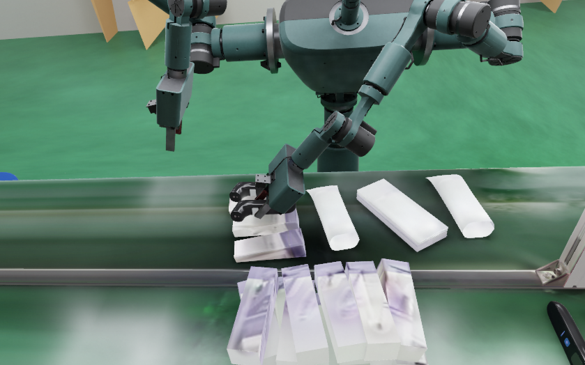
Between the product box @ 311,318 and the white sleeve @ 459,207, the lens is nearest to the product box.
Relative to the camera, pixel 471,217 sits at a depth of 90.4 cm.
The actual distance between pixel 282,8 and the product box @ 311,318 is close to 70.6 cm.
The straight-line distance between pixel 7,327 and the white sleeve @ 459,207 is 102.2 cm.
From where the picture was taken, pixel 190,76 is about 77.6 cm away.
